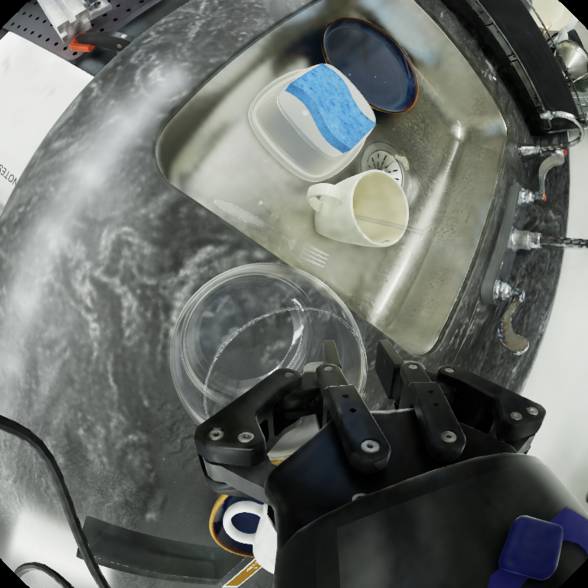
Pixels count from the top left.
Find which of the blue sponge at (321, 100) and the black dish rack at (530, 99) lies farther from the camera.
black dish rack
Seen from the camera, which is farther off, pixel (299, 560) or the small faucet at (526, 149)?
small faucet at (526, 149)
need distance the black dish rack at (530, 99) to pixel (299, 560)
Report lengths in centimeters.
76.1
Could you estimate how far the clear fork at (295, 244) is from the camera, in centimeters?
37.6
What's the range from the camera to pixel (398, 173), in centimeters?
44.6
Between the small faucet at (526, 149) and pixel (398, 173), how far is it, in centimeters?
30.5
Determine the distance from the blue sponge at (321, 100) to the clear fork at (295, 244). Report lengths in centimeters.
19.9
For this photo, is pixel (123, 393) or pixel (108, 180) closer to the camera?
pixel (108, 180)
